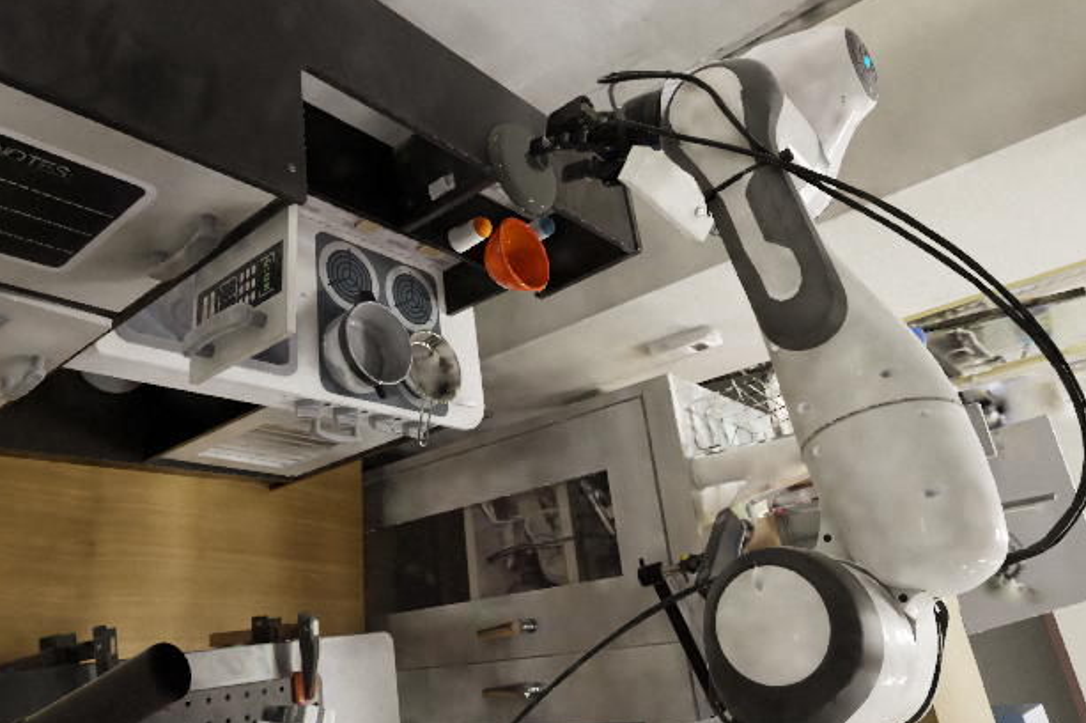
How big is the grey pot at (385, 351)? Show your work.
Physical size ≈ 12.9 cm
Opposite edges: (336, 317), (400, 380)
Size in the image = √((400 − 336)² + (380 − 317)²) = 90 px
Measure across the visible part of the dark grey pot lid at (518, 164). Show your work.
Physical size ≈ 11.5 cm
Opposite edges: (489, 129), (551, 205)
Size in the image = √((551 − 489)² + (205 − 129)²) = 98 px
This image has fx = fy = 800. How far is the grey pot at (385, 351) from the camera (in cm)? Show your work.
Depth = focal length × physical size ÷ size in the image = 800 × 12.9 ÷ 90 = 114.7 cm
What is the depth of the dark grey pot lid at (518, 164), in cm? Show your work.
Depth = focal length × physical size ÷ size in the image = 800 × 11.5 ÷ 98 = 93.9 cm
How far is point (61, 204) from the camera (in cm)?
64.4
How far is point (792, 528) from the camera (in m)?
1.271
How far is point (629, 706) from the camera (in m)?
1.358
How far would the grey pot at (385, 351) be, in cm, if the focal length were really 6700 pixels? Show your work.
Depth = focal length × physical size ÷ size in the image = 6700 × 12.9 ÷ 90 = 960.3 cm
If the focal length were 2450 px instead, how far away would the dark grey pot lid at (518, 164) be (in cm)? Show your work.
Depth = focal length × physical size ÷ size in the image = 2450 × 11.5 ÷ 98 = 287.5 cm
